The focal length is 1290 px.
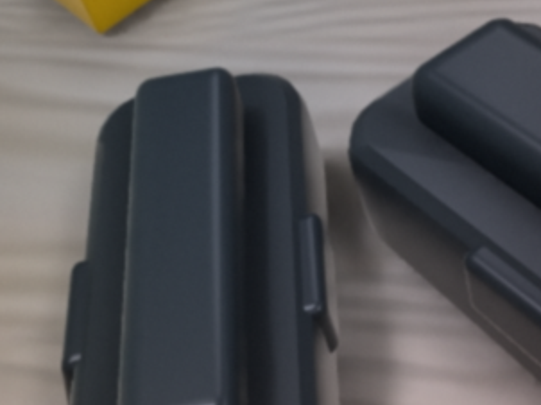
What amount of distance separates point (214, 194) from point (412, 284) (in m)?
0.049

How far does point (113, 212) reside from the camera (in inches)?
9.35

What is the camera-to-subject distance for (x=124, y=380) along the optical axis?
195 millimetres

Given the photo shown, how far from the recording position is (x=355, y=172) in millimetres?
235

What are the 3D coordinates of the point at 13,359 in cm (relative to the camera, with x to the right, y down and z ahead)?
(-5.1, 3.1, 25.8)

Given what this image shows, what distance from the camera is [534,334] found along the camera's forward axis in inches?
7.93

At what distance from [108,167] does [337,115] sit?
0.057 m

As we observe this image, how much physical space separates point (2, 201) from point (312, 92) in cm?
7.3

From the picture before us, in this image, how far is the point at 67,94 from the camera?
1.012 feet

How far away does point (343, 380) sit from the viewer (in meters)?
0.232

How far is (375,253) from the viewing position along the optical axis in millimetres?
250

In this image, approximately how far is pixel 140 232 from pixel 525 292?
6.3 cm

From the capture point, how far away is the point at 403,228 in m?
0.230

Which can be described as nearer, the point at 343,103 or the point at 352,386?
the point at 352,386

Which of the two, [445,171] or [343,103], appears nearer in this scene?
[445,171]

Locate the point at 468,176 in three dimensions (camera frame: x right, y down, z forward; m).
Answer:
(0.034, -0.004, 0.219)

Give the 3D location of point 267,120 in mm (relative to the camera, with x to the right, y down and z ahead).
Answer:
(0, -15, 242)

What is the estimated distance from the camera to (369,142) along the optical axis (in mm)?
231

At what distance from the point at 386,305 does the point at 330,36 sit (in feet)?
0.261

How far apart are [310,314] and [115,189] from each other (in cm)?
5.1

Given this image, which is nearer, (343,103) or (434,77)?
(434,77)
